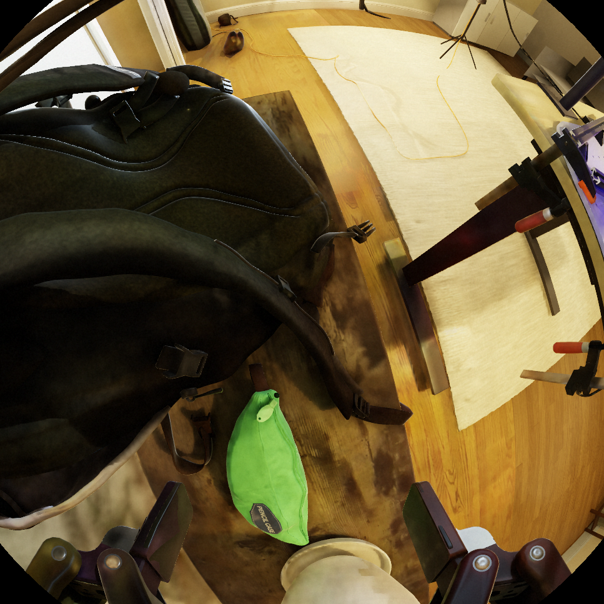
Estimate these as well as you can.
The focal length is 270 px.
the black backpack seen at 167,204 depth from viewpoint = 22 centimeters
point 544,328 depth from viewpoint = 109 centimeters
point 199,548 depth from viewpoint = 25 centimeters
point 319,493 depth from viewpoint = 27 centimeters
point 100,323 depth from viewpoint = 13 centimeters
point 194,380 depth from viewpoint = 19 centimeters
